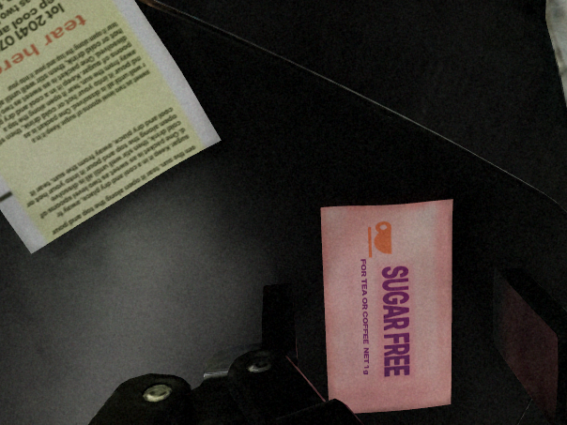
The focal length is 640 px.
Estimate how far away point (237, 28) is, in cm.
112.5
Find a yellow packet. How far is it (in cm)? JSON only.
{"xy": [72, 99], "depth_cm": 15.7}
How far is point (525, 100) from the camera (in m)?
1.173
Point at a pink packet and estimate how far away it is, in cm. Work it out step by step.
Position in the image: (398, 292)
Edges: (324, 309), (451, 304)
Size in pixels = √((451 - 324)² + (309 - 304)²) = 127 px
Real size ≈ 3.5 cm
Distance = focal length × real size / size in pixels = 640 × 3.5 / 127 = 17.6 cm
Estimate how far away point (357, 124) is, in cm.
16.7
